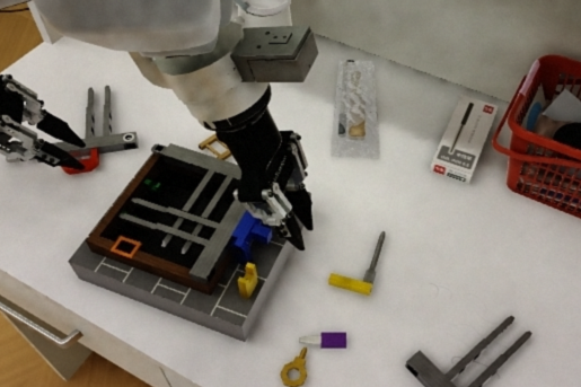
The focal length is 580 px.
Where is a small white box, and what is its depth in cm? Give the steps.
Location: (477, 124)
Endpoints: (445, 132), (483, 146)
Size in the image = sqrt((483 - 445)^2 + (146 - 132)^2) = 40 px
Real size ≈ 5.5 cm
Distance from the camera = focal length * real size / size in the image = 580 * 5.5 / 40 = 79.8 cm
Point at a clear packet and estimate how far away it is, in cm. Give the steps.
Location: (349, 123)
Endpoints: (335, 107), (376, 109)
Size in the image = sqrt((376 - 335)^2 + (109 - 107)^2) = 41 px
Real size ≈ 6.1 cm
Distance from the camera = focal length * real size / size in the image = 580 * 6.1 / 41 = 86.3 cm
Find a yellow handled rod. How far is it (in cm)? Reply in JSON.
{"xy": [370, 273], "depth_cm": 67.4}
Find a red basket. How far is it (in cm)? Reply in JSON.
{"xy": [520, 137], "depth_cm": 67.8}
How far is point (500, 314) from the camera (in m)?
0.659
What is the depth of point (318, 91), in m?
0.881
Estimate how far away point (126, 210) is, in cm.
67.3
